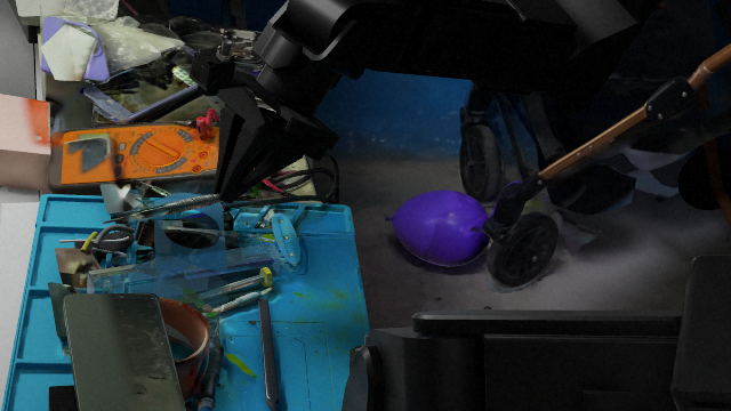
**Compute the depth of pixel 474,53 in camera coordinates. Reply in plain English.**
Looks like 109.3 centimeters.

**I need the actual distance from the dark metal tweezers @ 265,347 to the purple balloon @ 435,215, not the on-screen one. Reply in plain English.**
~137.6 centimeters

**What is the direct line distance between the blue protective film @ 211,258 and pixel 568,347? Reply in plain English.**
It's about 55.1 centimeters.

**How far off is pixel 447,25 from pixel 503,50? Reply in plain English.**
Around 8.4 centimeters.

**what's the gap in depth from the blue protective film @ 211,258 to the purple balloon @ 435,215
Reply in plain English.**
I'd say 129.7 centimeters.

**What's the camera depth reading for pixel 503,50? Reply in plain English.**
The camera is 111.4 centimeters from pixel 503,50.

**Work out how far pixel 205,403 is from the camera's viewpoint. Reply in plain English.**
95.2 centimeters or so.

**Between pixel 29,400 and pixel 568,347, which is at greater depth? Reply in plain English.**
Looks like pixel 29,400.

